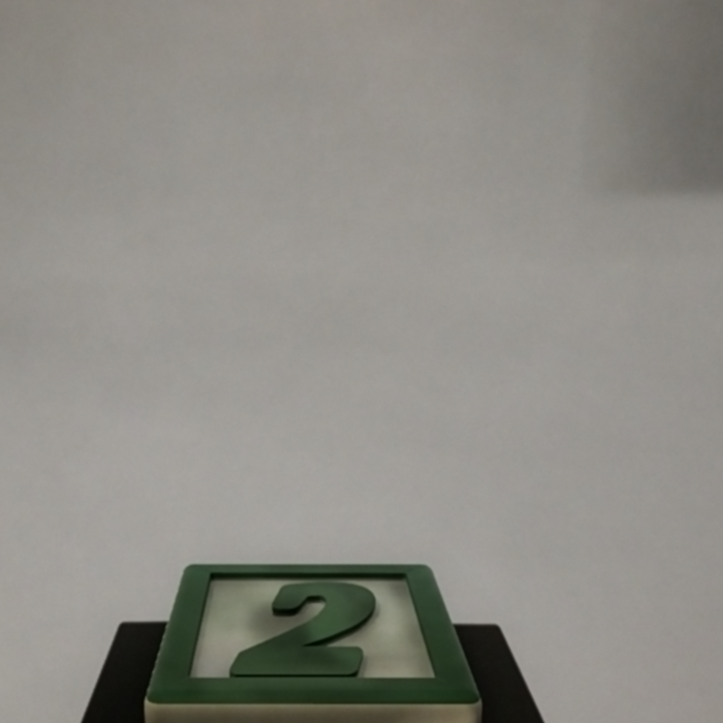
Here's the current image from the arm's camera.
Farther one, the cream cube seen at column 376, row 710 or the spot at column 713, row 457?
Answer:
the spot at column 713, row 457
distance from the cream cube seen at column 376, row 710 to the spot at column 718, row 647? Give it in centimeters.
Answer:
~13.3 centimeters
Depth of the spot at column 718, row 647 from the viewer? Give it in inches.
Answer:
~7.3 inches
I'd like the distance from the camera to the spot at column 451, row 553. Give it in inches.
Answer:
~7.0 inches
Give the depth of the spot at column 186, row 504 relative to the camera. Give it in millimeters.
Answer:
~171 millimeters
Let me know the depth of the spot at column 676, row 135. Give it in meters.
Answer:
~0.162 meters
